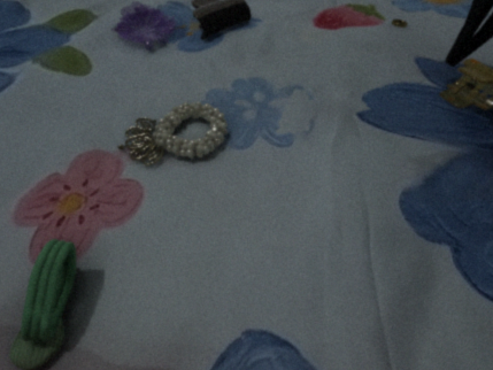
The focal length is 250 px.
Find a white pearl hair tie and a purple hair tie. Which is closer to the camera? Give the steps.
White pearl hair tie: at (164, 137), depth ≈ 19.6 cm
Purple hair tie: at (147, 27), depth ≈ 32.8 cm
Compare the depths: 19.6 < 32.8
Closer to the camera: white pearl hair tie
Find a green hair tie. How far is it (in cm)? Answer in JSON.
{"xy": [51, 279], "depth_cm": 11.3}
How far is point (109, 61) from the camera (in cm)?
29.3
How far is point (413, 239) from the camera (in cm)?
14.4
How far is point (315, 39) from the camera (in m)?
0.330
